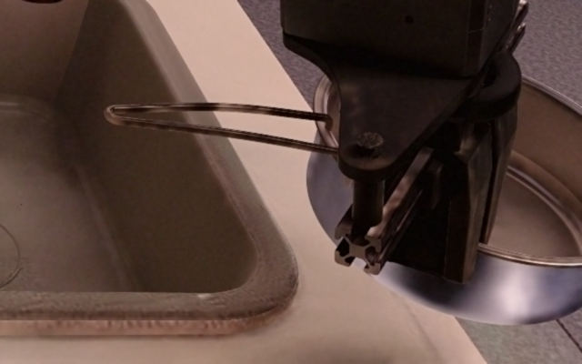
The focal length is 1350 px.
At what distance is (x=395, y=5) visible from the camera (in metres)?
0.28

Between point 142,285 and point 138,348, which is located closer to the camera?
point 138,348

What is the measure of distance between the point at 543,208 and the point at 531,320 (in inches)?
2.43

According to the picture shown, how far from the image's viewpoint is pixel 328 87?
0.37m

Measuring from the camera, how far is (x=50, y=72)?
1.906 feet

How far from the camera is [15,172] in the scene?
543 millimetres

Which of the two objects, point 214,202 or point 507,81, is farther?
point 214,202

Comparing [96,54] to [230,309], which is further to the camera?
[96,54]

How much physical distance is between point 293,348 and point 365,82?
12.7 centimetres

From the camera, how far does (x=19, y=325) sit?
36.0 cm

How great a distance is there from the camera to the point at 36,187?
0.54 meters

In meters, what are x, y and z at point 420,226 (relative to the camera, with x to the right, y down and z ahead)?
(0.031, 0.011, 0.322)

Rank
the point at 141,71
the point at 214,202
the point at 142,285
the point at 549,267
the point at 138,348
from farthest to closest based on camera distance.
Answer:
the point at 141,71
the point at 142,285
the point at 214,202
the point at 138,348
the point at 549,267

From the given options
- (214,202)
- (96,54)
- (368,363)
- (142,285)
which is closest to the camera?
(368,363)

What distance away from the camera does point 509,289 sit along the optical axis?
1.113 feet

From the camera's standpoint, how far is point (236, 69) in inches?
21.26

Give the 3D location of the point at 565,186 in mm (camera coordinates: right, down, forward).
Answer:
(83, 1, 407)

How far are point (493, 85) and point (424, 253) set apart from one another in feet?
0.17

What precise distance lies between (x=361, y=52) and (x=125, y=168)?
246mm

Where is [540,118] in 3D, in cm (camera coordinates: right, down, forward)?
(7.5, -1.9, 40.7)

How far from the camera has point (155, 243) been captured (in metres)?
0.49

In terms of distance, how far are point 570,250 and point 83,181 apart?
0.761ft

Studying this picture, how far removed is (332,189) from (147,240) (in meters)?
0.16
